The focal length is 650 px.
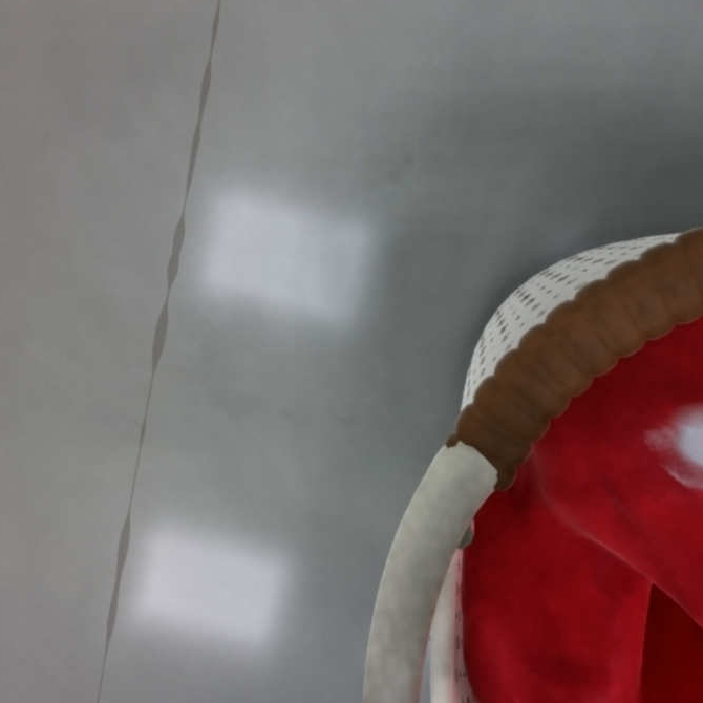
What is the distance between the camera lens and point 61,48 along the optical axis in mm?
244

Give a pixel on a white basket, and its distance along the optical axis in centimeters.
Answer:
(527,333), 11.2 centimeters

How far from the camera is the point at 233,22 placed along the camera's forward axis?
9.38 inches

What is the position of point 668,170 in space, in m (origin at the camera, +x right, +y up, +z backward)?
(0.120, 0.068, -0.242)

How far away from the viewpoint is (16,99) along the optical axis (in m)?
0.249

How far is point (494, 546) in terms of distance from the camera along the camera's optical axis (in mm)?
210

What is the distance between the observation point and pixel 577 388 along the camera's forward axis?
0.355ft

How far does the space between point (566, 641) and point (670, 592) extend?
0.146 ft

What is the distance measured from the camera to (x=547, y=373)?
0.107 m

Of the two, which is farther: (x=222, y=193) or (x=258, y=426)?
(x=258, y=426)

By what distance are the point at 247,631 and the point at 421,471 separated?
0.113 m

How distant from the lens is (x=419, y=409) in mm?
271

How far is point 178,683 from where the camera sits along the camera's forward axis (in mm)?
310

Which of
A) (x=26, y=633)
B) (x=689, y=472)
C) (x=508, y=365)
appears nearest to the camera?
(x=508, y=365)

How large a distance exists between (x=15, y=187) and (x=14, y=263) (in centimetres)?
3.0

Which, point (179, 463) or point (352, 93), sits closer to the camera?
point (352, 93)

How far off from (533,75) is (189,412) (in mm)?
191

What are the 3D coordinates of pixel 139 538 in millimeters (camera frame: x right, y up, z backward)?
(-95, -84, -292)
